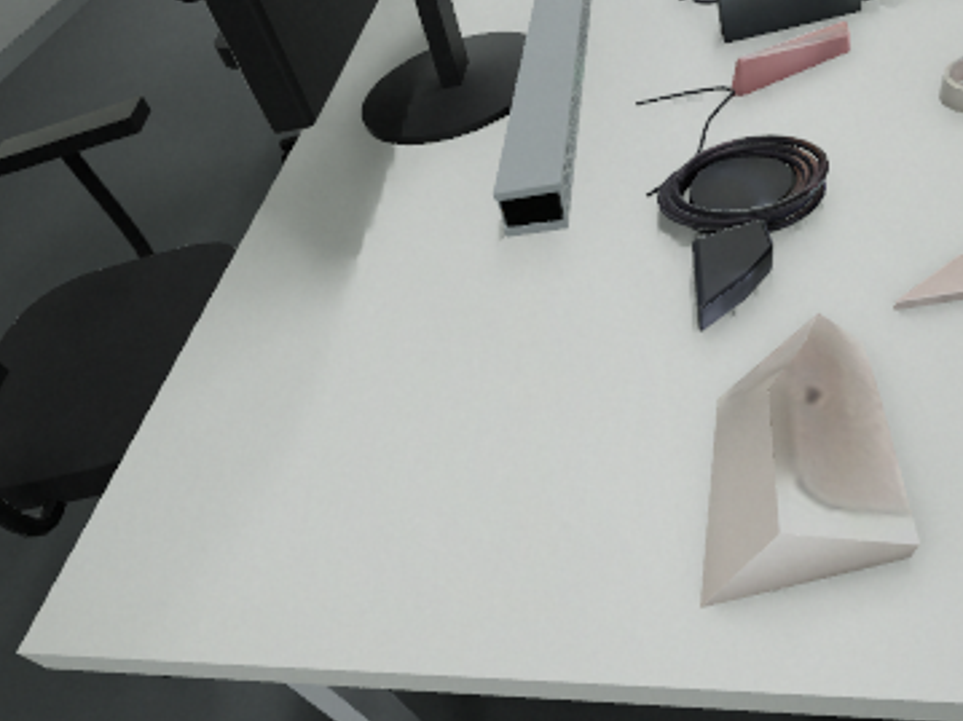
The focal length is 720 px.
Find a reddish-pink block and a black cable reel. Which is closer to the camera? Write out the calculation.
Reddish-pink block: at (755, 65), depth ≈ 56.7 cm
Black cable reel: at (741, 164), depth ≈ 50.4 cm
Comparison: 50.4 < 56.7
Closer to the camera: black cable reel
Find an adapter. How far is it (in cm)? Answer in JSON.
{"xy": [781, 9], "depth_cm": 61.5}
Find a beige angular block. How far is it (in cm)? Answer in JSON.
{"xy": [827, 454], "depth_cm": 33.7}
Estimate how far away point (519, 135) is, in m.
0.57
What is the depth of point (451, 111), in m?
0.69
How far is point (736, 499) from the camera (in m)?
0.35
